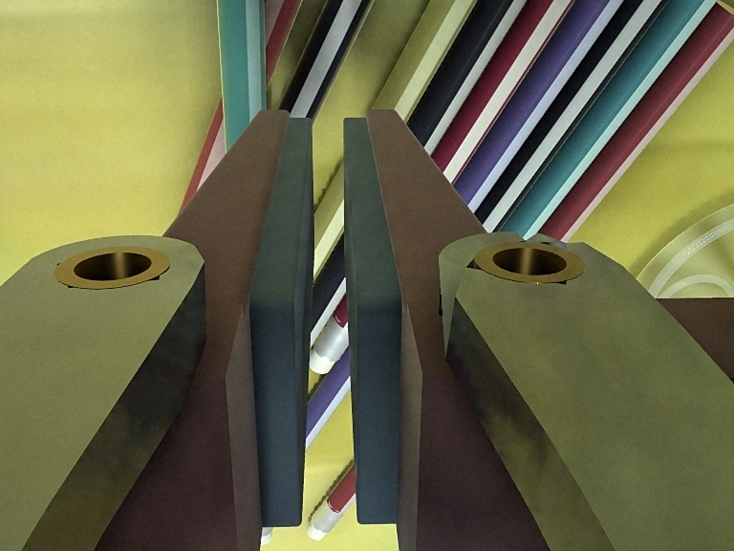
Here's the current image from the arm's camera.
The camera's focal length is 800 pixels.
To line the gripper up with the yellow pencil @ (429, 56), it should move 1.8 centimeters right and 1.3 centimeters up.
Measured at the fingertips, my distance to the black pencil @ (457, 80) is 4.6 centimeters.
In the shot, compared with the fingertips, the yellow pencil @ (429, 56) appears higher.
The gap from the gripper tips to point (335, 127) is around 4.9 centimeters.
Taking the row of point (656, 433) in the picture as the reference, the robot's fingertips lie above it.
